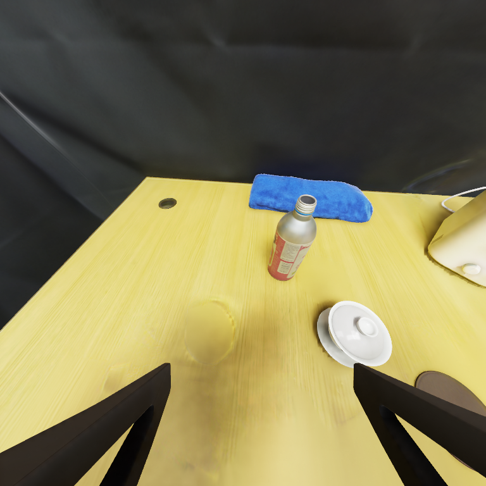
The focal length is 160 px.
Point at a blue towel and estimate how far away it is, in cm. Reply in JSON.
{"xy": [335, 202], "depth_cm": 47.6}
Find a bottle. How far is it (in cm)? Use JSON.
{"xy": [281, 267], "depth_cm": 31.2}
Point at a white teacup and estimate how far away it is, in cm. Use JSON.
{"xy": [373, 362], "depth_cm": 21.7}
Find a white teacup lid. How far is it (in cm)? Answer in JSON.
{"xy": [361, 326], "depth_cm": 22.7}
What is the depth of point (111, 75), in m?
0.379
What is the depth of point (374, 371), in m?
0.067
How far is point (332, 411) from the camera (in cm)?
22.7
